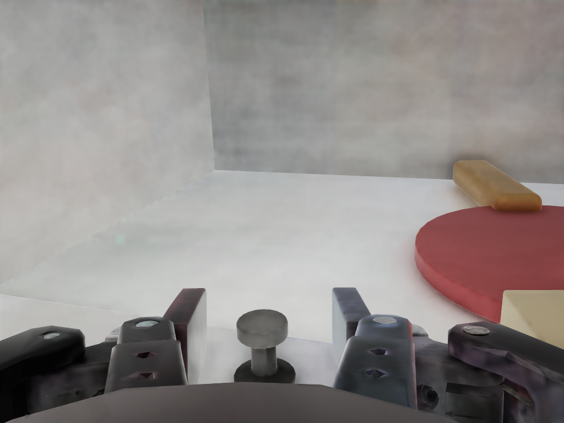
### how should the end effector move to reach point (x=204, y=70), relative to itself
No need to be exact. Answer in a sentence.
Reaching point (x=204, y=70) means the fingers travel 3in to the left, 5in up and 13in forward.

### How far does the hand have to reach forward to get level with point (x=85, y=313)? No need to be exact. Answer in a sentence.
Projected onto the approach axis, the distance from the fingertips to point (x=85, y=313) comes to 2in.

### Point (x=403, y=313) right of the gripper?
Yes

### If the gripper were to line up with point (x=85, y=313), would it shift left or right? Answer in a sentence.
With respect to the fingers, point (x=85, y=313) is located on the left.

